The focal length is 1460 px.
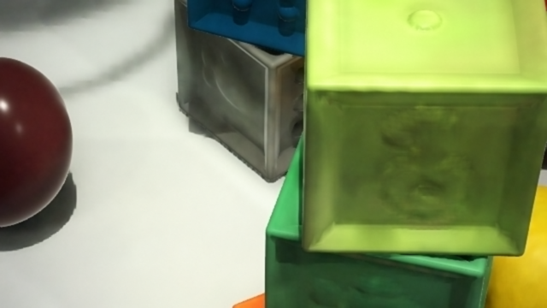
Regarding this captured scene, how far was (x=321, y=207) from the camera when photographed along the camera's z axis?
0.338 metres

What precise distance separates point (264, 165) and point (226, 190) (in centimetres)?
1.6

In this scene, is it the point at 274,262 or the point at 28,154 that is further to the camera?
the point at 28,154

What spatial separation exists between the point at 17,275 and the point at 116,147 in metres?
0.069

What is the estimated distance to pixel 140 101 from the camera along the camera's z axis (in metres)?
0.552

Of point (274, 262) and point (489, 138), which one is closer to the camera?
point (489, 138)

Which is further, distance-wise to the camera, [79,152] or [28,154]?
[79,152]

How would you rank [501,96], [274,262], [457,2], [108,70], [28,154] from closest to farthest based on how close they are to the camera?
[501,96] → [457,2] → [274,262] → [28,154] → [108,70]

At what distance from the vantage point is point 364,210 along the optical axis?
0.341 meters

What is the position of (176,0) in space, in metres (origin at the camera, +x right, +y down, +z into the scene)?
(-0.034, -0.054, 0.513)

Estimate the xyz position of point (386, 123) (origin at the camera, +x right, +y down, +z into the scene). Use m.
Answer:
(0.025, -0.007, 0.322)

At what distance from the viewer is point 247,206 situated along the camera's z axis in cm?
51.2

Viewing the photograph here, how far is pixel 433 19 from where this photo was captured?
0.330m

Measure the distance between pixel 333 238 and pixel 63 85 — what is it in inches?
9.32

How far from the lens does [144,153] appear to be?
53.1 centimetres

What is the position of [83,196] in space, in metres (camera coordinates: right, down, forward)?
(-0.067, 0.015, 0.514)

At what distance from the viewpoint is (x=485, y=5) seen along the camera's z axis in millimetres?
336

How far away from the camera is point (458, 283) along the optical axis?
1.157ft

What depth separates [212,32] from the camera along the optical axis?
0.493 meters

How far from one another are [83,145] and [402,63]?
0.772 feet

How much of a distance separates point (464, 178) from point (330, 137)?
0.109ft

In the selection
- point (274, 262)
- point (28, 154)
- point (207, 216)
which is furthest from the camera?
point (207, 216)

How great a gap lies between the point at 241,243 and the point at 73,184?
0.066 meters
